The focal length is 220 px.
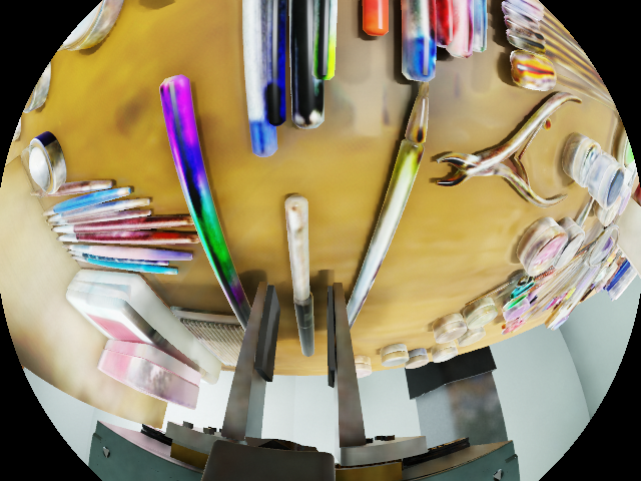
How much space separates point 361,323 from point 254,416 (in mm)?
104

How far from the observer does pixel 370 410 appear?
4.103 feet

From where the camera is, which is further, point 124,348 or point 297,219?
point 124,348

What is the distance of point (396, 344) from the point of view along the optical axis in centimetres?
18.0

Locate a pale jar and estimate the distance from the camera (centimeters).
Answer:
(446, 334), 14.3 centimeters

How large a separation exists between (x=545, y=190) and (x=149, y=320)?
261 mm

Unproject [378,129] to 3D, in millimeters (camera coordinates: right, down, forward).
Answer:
(20, -38, 68)

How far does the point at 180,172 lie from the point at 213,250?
0.115 feet

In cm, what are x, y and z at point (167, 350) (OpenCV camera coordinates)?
(-11.9, 8.5, 13.1)

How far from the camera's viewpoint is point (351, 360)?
73 mm

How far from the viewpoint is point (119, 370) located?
0.102m

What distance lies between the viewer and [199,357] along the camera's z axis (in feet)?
0.554

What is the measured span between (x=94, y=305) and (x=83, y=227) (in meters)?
0.055

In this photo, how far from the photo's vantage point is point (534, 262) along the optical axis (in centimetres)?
9.0

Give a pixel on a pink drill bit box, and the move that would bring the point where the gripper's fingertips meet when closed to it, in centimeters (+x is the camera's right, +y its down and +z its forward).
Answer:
[123, 364], offset (-14.3, 6.7, -0.3)

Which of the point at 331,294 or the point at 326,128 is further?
the point at 331,294

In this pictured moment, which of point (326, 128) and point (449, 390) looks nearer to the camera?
point (326, 128)

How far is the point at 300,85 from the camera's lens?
0.051m

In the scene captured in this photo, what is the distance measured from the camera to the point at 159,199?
8.4cm
